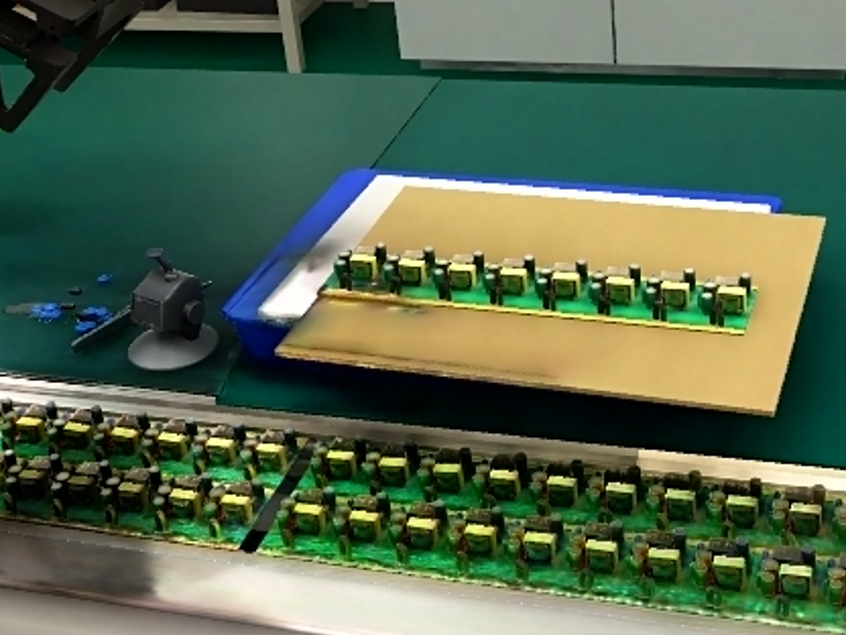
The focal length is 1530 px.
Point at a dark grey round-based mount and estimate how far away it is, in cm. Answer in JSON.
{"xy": [173, 324], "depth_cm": 90.8}
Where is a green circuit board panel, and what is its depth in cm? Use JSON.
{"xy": [212, 487], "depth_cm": 82.2}
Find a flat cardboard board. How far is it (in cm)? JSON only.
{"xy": [623, 363], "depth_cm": 78.8}
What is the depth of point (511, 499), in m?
0.791
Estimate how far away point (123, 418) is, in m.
0.886
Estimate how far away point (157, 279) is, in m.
0.914
